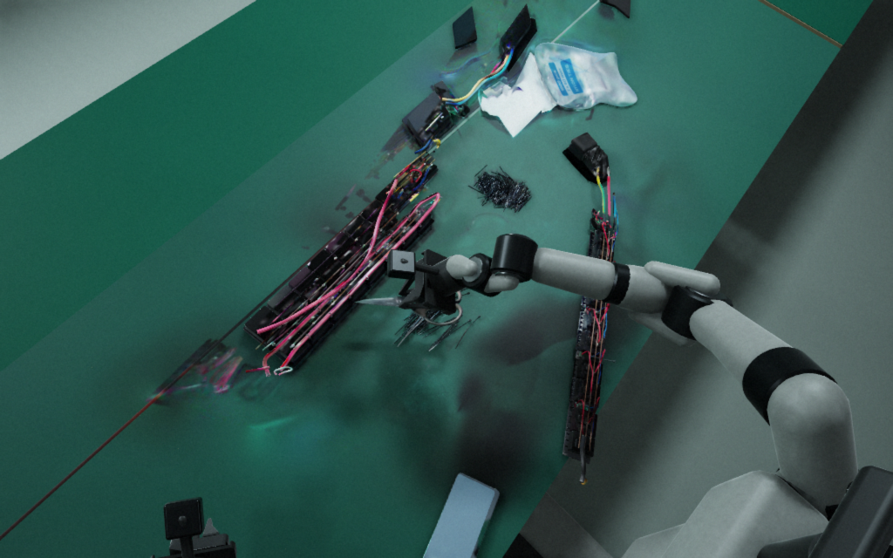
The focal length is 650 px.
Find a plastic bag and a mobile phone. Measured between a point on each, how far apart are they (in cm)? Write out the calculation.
Plastic bag: pixel (574, 70), depth ≈ 157.6 cm
Mobile phone: pixel (459, 510), depth ≈ 106.2 cm
Difference in the image plane ≈ 92.6 cm
Depth difference = 157.6 - 106.2 = 51.4 cm
Total distance = √(difference in the image plane² + depth difference²) = √(92.6² + 51.4²) = 105.9 cm
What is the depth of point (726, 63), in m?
1.703
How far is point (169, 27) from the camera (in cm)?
249.3
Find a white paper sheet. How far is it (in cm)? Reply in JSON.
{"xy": [520, 107], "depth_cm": 151.7}
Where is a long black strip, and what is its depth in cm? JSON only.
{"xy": [324, 314], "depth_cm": 118.7}
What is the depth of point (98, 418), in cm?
105.6
